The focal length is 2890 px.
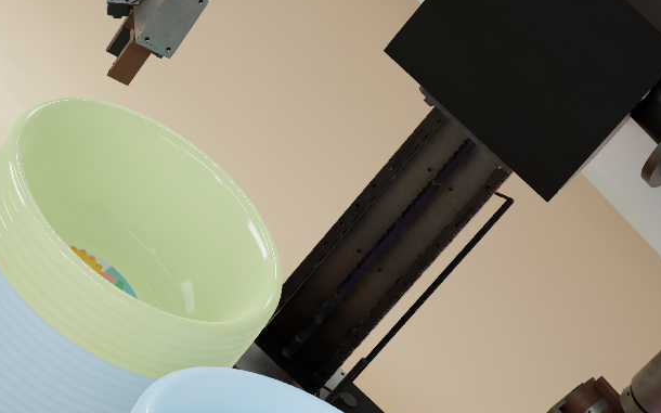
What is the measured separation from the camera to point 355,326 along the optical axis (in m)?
4.17

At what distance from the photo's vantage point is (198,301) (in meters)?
3.23

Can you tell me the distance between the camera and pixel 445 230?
4016 mm

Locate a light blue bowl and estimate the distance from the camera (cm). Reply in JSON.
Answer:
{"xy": [33, 327], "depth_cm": 300.3}

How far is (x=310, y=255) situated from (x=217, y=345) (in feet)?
3.55

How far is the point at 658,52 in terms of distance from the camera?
352.8 centimetres

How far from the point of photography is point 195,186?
128.19 inches

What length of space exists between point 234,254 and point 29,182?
24.1 cm

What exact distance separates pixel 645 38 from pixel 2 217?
3.002 feet

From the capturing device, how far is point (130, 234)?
3276 millimetres

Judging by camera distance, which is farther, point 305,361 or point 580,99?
point 305,361

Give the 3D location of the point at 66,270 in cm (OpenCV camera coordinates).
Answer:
(-27.1, 6.6, 297.0)

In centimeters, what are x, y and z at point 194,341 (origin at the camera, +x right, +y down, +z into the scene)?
(-14.2, 14.1, 301.9)

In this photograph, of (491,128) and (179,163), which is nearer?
(179,163)

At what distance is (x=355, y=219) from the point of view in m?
4.08

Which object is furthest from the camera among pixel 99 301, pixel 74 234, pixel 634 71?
pixel 634 71

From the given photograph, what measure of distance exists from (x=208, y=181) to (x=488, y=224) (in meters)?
0.90

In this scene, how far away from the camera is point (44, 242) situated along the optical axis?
9.761 ft

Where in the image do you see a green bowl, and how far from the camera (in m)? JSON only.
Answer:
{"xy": [118, 232], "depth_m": 3.274}
